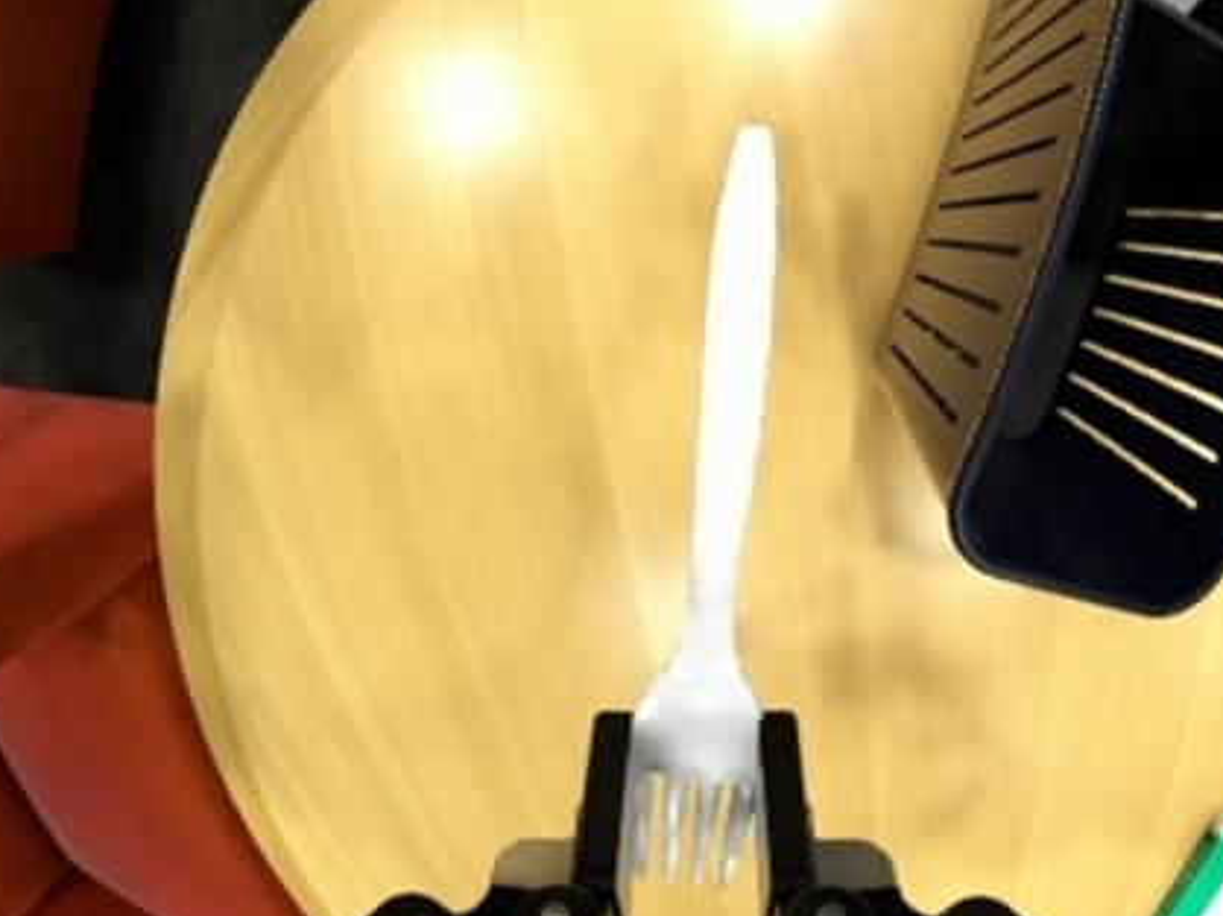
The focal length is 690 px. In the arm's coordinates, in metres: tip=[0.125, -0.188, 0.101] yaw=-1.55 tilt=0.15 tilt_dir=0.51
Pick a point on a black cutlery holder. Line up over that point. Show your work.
Black cutlery holder: at (1010, 481)
Spot straight below the gripper: (724, 509)
Error right in the picture ≈ 0.069 m
Error up in the picture ≈ 0.037 m
Picture right, in the arm's axes = (cos(yaw), sin(yaw)) = (cos(-1.55), sin(-1.55)) = (0.021, -1.000)
Picture up, in the arm's axes = (-sin(yaw), cos(yaw)) = (1.000, 0.021)
Move = error right * picture right + error up * picture up = 0.069 * (0.021, -1.000) + 0.037 * (1.000, 0.021) = (0.038, -0.068) m
Goal = tip + move = (0.125, -0.188) + (0.038, -0.068) = (0.163, -0.256) m
Distance to move = sqrt(0.038^2 + (-0.068)^2) = 0.078 m
Lined up before the move (within 0.02 m)? 0.078 >= 0.02, so no
